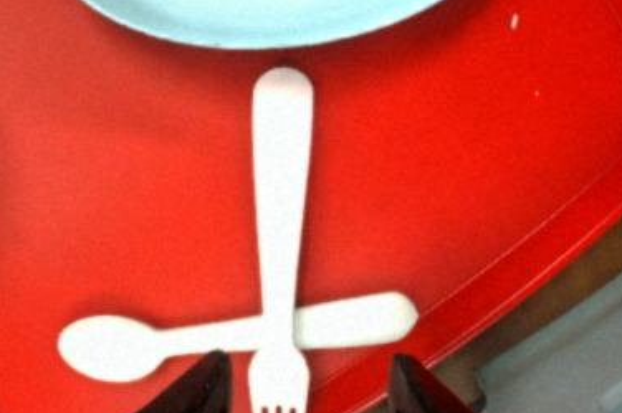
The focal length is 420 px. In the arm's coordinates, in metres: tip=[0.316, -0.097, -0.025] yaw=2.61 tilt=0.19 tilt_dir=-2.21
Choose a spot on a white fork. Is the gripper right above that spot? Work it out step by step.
White fork: at (267, 374)
Spot straight below the gripper: (309, 271)
Error right in the picture ≈ -0.017 m
Error up in the picture ≈ -0.044 m
Picture right, in the arm's axes = (cos(yaw), sin(yaw)) = (cos(2.61), sin(2.61)) = (-0.862, 0.507)
Picture up, in the arm's axes = (-sin(yaw), cos(yaw)) = (-0.507, -0.862)
Move = error right * picture right + error up * picture up = -0.017 * (-0.862, 0.507) + (-0.044) * (-0.507, -0.862) = (0.037, 0.029) m
New position = tip + move = (0.316, -0.097) + (0.037, 0.029) = (0.353, -0.068) m
Distance to move = sqrt(0.037^2 + 0.029^2) = 0.047 m
Lined up (within 0.02 m)? 0.047 >= 0.02, so no
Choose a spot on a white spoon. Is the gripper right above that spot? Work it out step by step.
White spoon: at (85, 346)
Spot straight below the gripper: (309, 271)
Error right in the picture ≈ -0.102 m
Error up in the picture ≈ -0.037 m
Picture right, in the arm's axes = (cos(yaw), sin(yaw)) = (cos(2.61), sin(2.61)) = (-0.862, 0.507)
Picture up, in the arm's axes = (-sin(yaw), cos(yaw)) = (-0.507, -0.862)
Move = error right * picture right + error up * picture up = -0.102 * (-0.862, 0.507) + (-0.037) * (-0.507, -0.862) = (0.107, -0.020) m
New position = tip + move = (0.316, -0.097) + (0.107, -0.020) = (0.423, -0.117) m
Distance to move = sqrt(0.107^2 + (-0.020)^2) = 0.109 m
Lined up (within 0.02 m)? 0.109 >= 0.02, so no
